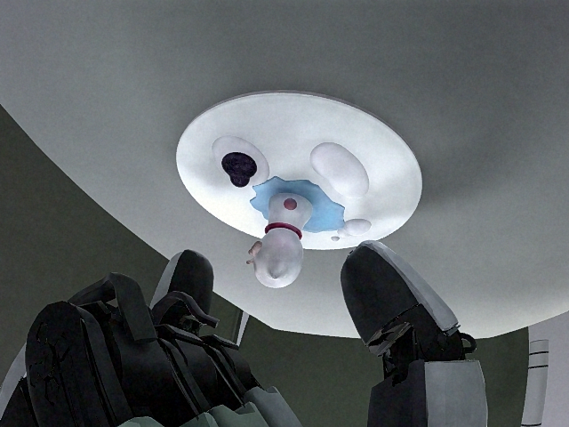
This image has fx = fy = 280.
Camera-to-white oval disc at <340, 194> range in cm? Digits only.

10.8

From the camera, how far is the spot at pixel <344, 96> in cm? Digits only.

7.4

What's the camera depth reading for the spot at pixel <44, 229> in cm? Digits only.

26.8

